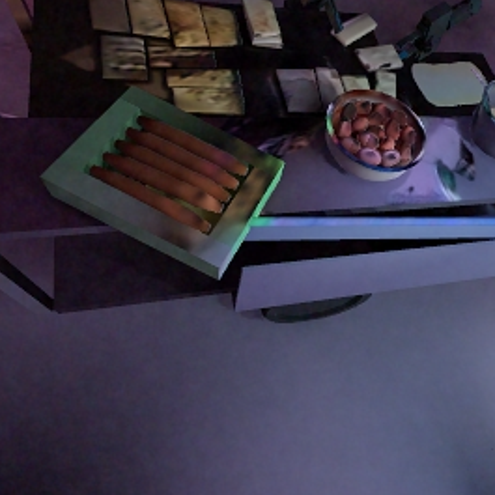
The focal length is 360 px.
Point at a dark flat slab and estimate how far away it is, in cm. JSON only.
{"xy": [53, 81], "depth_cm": 88.8}
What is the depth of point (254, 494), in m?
1.558
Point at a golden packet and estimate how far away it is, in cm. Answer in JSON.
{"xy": [182, 14], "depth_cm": 104.8}
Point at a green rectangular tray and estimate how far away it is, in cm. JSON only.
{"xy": [185, 157], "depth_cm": 73.4}
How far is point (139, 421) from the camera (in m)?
1.579
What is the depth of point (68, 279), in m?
1.038
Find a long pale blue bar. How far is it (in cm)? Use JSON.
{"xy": [432, 228], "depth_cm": 87.7}
